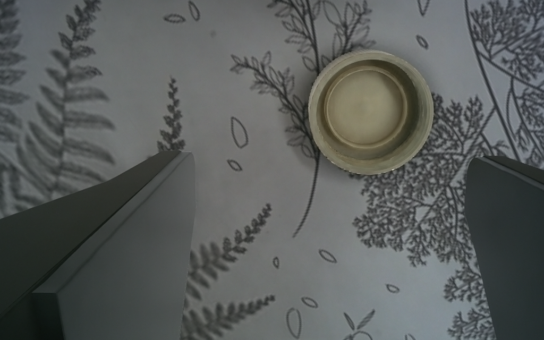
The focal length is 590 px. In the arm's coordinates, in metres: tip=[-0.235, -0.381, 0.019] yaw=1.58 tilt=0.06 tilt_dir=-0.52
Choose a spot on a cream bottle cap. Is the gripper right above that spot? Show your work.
Cream bottle cap: at (348, 105)
Spot straight below the gripper: (318, 165)
Offset right in the picture ≈ 0.007 m
Offset up in the picture ≈ 0.016 m
Picture right, in the arm's axes = (cos(yaw), sin(yaw)) = (cos(1.58), sin(1.58)) = (-0.009, 1.000)
Picture up, in the arm's axes = (-sin(yaw), cos(yaw)) = (-1.000, -0.009)
Move = offset right · picture right + offset up · picture up = 0.007 · (-0.009, 1.000) + 0.016 · (-1.000, -0.009) = (-0.016, 0.007) m
New position = tip + move = (-0.235, -0.381) + (-0.016, 0.007) = (-0.251, -0.374) m
Length of the move = √((-0.016)² + 0.007²) = 0.017 m
Lined up (within 0.02 m)? 0.017 < 0.02, so yes
